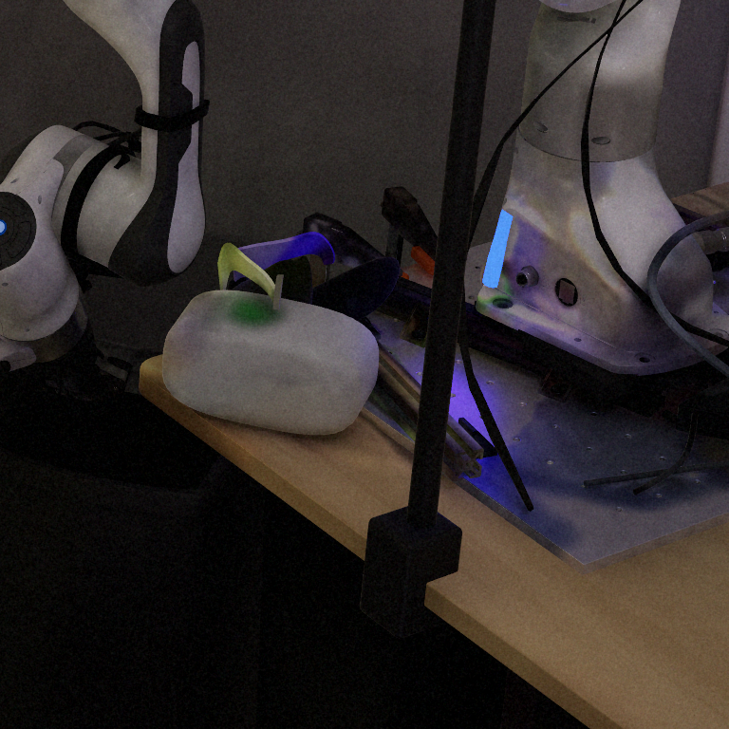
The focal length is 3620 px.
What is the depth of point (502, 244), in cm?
293.3
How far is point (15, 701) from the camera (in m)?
3.572
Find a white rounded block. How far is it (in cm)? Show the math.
Position in the image: (210, 366)
Endpoints: (185, 309), (378, 347)
Size in pixels = sqrt((378 - 185)^2 + (347 - 309)^2) = 197 px
Physical size ≈ 15.5 cm
Distance = focal length * physical size / size in pixels = 3620 * 15.5 / 197 = 284.8 cm
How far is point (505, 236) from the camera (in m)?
2.929
